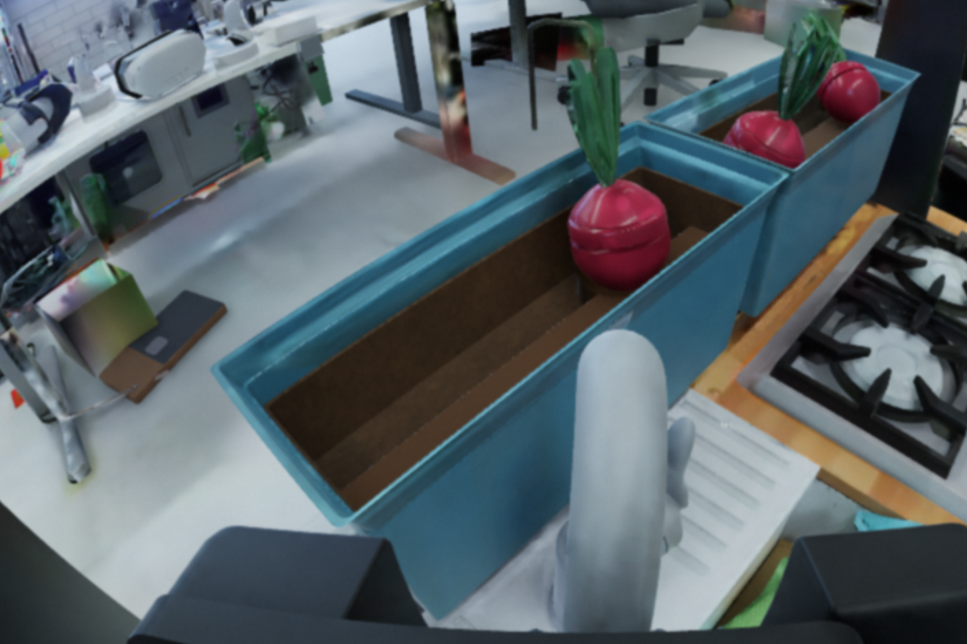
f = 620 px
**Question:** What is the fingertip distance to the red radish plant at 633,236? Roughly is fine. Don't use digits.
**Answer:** eighteen centimetres

